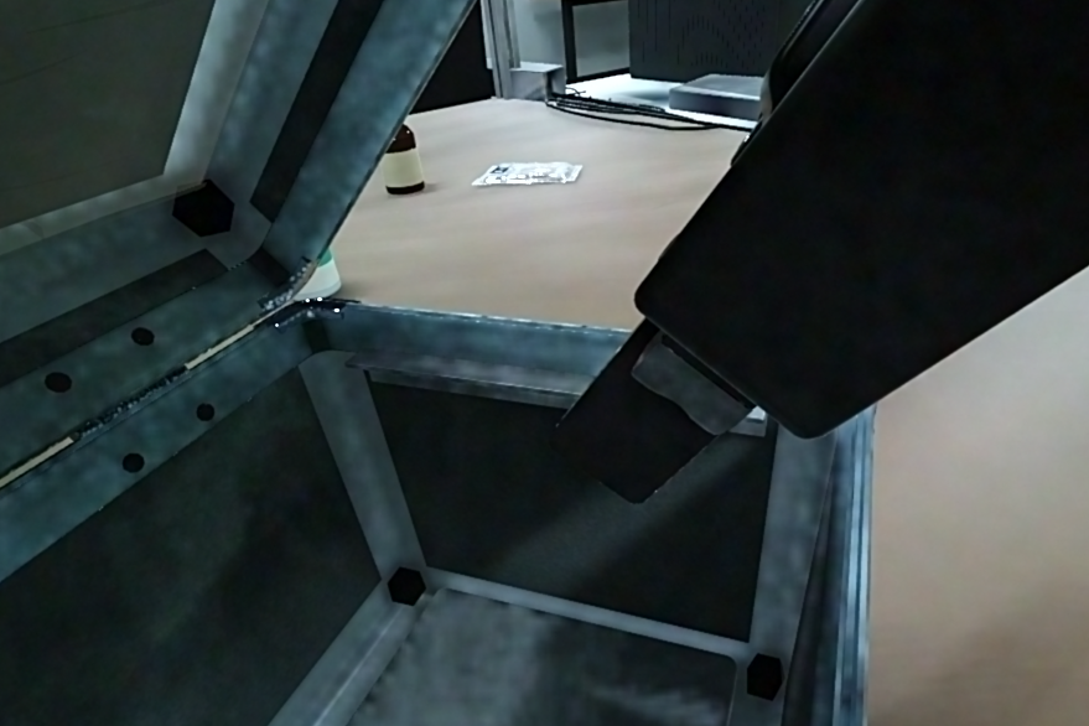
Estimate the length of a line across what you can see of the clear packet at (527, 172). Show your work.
Real span: about 11.4 cm
Edge pixels: (485, 174), (578, 171)
Span in pixels = sqrt((578 - 485)^2 + (174 - 171)^2) = 93 px
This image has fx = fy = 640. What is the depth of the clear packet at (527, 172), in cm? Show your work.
Depth = focal length * real span / span in pixels = 640 * 11.4 / 93 = 78.5 cm
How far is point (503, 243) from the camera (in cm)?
58.2
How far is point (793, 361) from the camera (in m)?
0.067
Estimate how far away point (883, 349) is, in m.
0.062
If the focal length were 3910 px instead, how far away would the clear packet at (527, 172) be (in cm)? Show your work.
Depth = focal length * real span / span in pixels = 3910 * 11.4 / 93 = 479.3 cm
